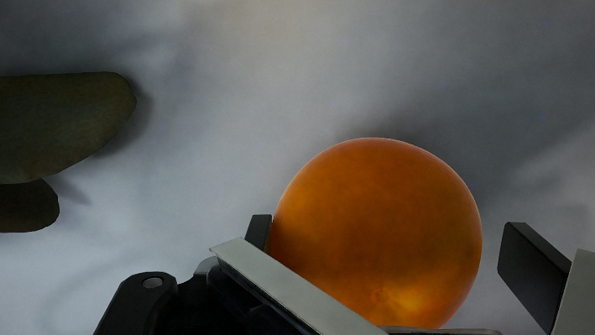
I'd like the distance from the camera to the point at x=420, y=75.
~0.168 metres

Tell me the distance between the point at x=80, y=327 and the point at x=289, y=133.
~0.143 metres

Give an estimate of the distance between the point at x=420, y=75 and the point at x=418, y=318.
~0.093 metres

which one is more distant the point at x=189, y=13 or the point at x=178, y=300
the point at x=189, y=13

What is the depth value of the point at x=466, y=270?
~0.129 metres

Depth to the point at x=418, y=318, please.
~0.127 metres

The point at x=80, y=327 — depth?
~0.211 metres

